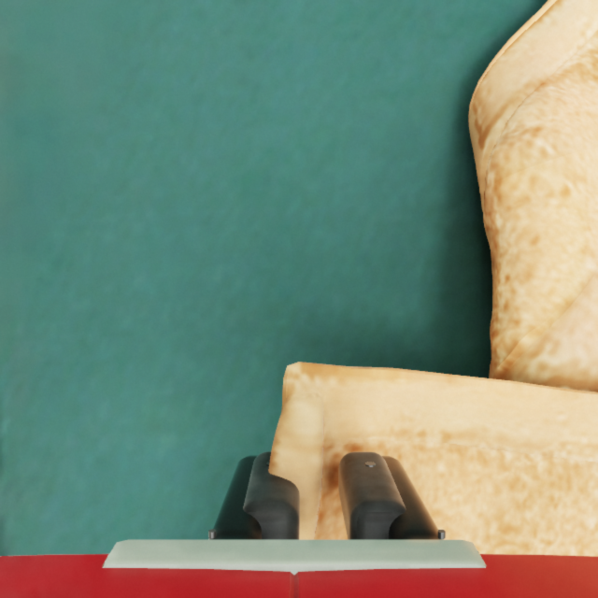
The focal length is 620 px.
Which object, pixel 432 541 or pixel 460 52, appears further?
pixel 460 52

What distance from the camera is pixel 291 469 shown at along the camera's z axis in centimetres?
11.8

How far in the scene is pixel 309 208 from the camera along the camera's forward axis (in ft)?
0.658

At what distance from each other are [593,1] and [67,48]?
0.163 m

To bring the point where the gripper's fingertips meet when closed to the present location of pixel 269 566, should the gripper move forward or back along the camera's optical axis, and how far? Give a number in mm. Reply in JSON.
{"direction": "back", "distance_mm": 81}

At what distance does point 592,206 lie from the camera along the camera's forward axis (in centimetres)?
16.6

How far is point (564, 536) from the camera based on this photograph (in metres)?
0.159

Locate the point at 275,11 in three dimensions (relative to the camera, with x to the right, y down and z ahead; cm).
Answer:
(-0.7, -9.0, 19.6)

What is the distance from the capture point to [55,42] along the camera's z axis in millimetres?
197

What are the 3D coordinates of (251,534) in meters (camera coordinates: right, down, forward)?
(-0.007, 0.037, 0.099)

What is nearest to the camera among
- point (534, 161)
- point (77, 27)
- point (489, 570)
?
point (489, 570)

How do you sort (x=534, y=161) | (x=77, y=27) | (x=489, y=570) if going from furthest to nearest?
(x=77, y=27) → (x=534, y=161) → (x=489, y=570)

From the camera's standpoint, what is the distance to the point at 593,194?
16.7cm

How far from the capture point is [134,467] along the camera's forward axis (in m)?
0.207

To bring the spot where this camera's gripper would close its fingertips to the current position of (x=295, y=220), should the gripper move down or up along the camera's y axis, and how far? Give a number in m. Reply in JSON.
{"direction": "up", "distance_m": 0.062}

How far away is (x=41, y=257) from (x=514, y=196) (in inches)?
5.77

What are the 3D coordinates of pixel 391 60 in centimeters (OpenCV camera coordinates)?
(2.9, -7.5, 19.7)

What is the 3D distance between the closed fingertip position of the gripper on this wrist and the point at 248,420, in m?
0.070

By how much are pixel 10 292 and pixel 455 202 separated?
14.7 centimetres

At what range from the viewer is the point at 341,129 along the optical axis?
0.198 metres

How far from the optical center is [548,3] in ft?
0.620

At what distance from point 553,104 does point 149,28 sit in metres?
0.124

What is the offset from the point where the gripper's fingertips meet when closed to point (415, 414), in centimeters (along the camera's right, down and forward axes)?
(2.9, -0.8, 1.7)

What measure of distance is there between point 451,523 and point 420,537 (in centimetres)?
6.6

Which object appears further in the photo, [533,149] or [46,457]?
[46,457]

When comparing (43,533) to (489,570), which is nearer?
(489,570)
